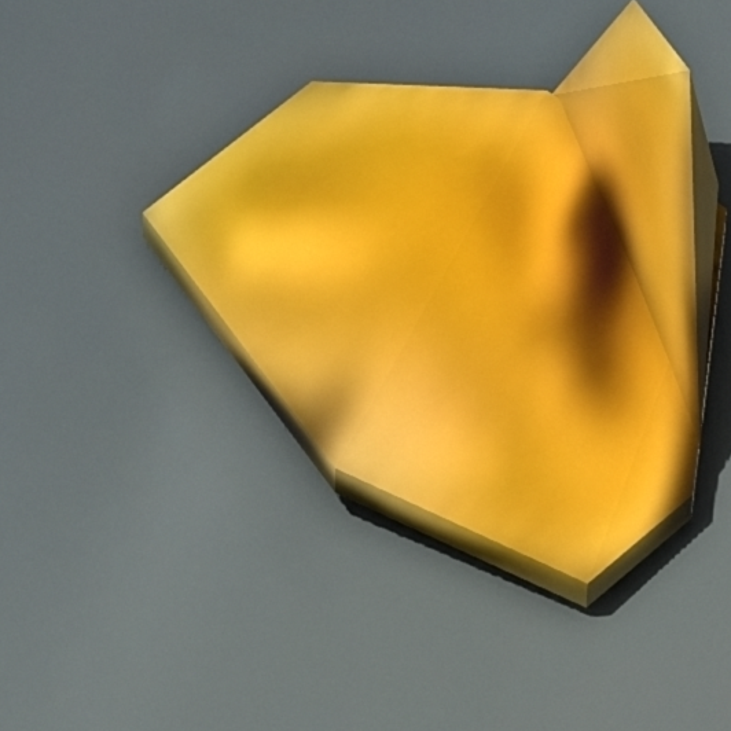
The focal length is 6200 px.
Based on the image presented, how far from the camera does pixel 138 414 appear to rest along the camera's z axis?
52.8cm

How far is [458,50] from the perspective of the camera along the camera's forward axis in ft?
1.824

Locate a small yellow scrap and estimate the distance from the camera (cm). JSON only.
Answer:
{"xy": [437, 297], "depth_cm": 52.9}

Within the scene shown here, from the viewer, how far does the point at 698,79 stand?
55.4 centimetres

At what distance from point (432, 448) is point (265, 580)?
18mm

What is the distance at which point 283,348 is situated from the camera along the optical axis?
526 mm

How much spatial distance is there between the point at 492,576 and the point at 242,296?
3.5 cm

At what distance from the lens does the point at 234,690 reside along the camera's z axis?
508mm

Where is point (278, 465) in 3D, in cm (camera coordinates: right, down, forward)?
(-0.7, 0.8, 52.4)

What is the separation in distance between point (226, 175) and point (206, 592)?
0.044 metres

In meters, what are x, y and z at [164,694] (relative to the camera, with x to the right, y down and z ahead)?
(-0.016, 0.027, 0.508)

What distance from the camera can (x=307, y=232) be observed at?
1.756 ft

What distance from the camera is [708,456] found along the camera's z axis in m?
0.525

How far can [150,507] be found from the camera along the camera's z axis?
521 mm
